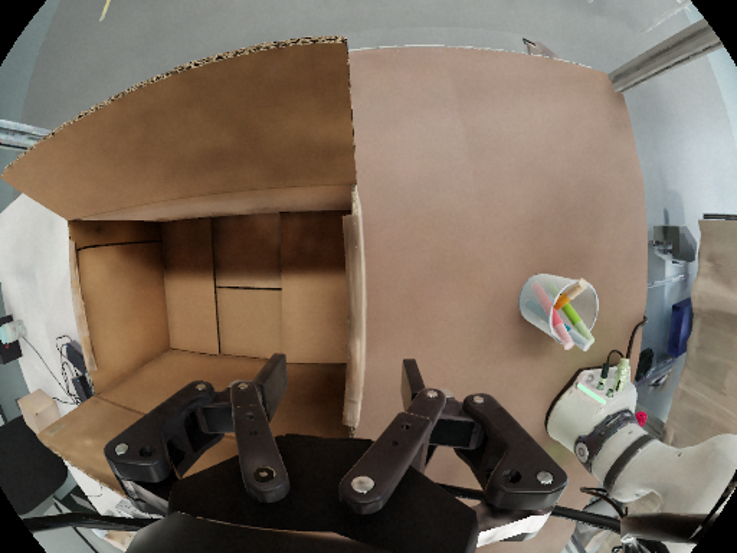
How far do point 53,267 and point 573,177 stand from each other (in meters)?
1.139

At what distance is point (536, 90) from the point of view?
1.204 feet

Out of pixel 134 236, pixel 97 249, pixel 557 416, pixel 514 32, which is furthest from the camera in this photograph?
pixel 514 32

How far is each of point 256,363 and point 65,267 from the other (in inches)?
22.39

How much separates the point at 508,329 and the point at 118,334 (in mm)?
584

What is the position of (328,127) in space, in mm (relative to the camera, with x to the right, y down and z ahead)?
(-21, -80, 143)

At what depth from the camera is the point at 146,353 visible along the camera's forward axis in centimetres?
35.3

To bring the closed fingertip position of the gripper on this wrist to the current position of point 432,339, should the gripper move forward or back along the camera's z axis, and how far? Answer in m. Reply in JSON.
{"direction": "forward", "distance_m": 0.266}

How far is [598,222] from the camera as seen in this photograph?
0.395m

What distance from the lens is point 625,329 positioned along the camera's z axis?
1.387 ft

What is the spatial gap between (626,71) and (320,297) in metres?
0.715

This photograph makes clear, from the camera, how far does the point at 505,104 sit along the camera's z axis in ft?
1.225

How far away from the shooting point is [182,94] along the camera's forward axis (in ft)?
0.344

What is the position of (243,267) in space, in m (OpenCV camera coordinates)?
(-0.185, -0.014, 0.407)

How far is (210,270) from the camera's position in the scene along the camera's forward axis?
401 millimetres

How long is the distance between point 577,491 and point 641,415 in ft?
1.294

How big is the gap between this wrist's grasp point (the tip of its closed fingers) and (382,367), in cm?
28.9

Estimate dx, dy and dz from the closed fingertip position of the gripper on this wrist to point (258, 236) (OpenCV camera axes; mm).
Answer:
(-146, -110, 240)

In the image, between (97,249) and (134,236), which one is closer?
(97,249)

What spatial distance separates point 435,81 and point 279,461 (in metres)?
0.482

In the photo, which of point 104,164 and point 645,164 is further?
point 645,164

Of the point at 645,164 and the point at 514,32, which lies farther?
the point at 645,164

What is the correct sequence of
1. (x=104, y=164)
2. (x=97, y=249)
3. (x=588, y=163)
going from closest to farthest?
1. (x=104, y=164)
2. (x=97, y=249)
3. (x=588, y=163)

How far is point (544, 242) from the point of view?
1.319 ft

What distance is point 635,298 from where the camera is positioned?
0.414m

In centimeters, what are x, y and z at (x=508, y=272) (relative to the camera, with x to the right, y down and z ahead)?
(21.4, -0.5, 41.0)

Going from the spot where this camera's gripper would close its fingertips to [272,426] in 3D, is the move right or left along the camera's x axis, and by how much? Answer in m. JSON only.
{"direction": "left", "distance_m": 0.084}
